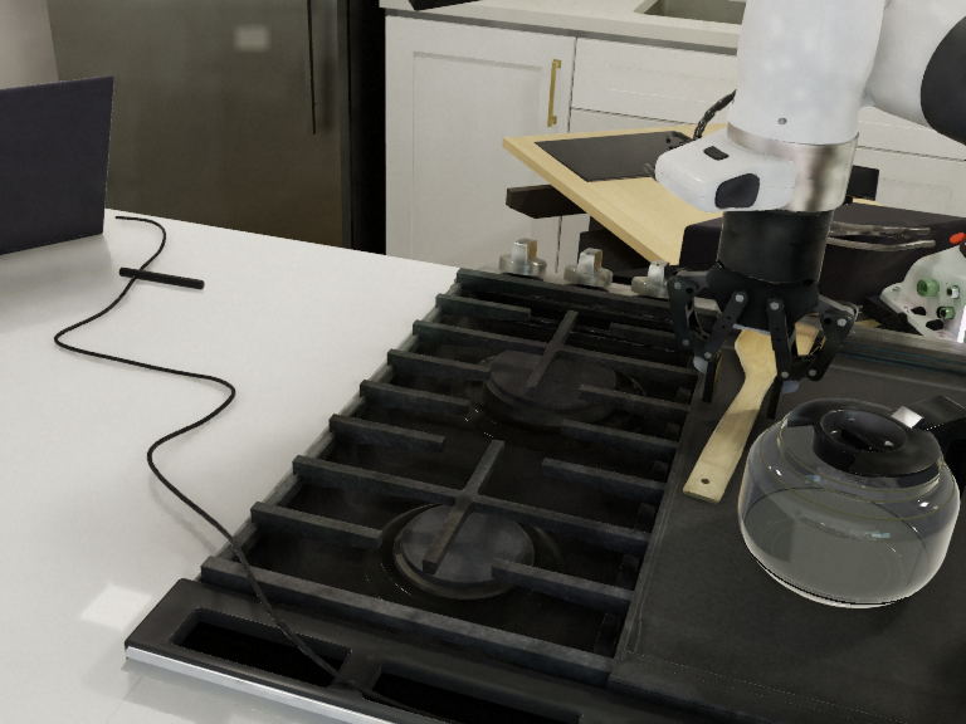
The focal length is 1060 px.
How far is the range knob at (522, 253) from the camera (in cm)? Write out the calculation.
True span ~ 3.9 cm
Edges: (522, 238), (522, 275)
Span in pixels = 275 - 238 = 37 px
Distance = focal length * true span / span in pixels = 1060 * 3.9 / 37 = 111.7 cm
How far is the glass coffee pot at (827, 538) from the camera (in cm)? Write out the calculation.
True span ~ 12.7 cm
Edges: (738, 501), (960, 501)
Span in pixels = 960 - 738 = 222 px
Distance = focal length * true span / span in pixels = 1060 * 12.7 / 222 = 60.6 cm
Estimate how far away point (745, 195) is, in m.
0.709
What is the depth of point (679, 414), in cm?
83.8
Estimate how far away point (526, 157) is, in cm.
204.4
